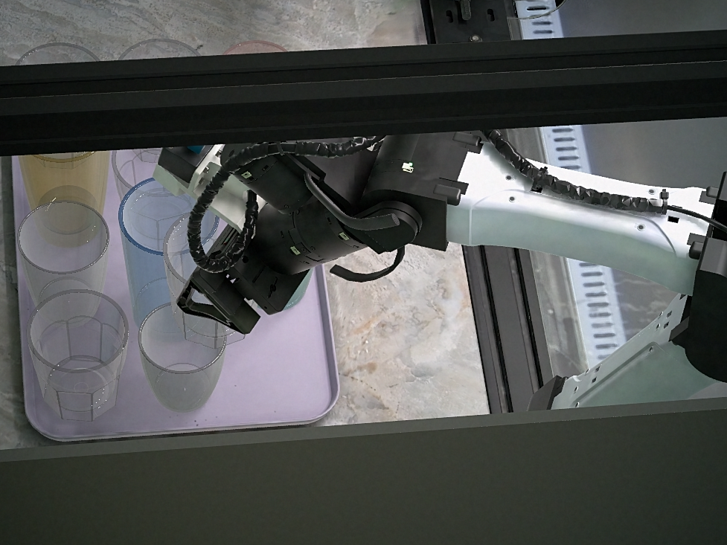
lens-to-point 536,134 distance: 2.39 metres
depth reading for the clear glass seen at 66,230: 2.22 metres
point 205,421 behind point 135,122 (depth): 1.02 metres
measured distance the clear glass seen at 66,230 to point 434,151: 0.50 metres
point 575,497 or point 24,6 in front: Point 575,497
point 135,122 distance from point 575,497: 0.26 metres
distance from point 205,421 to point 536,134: 0.44 metres
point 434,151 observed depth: 1.82 metres
